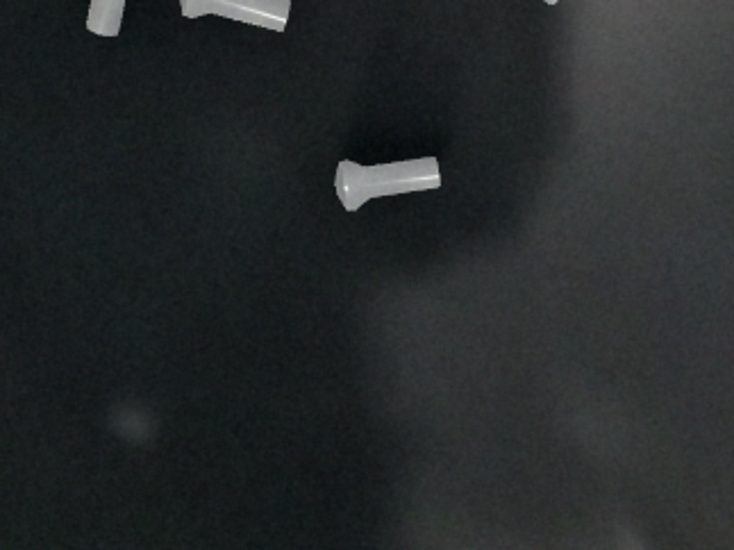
how far between the spot at (x=107, y=1) and the spot at (x=237, y=3)
Use cm.
Roughly 1.5 cm in a straight line.

Tell me the distance between the camera and the spot at (x=237, y=3). Use cm.
I'd estimate 17.3 cm.

Would the spot at (x=221, y=14) be more than 40 cm from the camera in this shot?
no

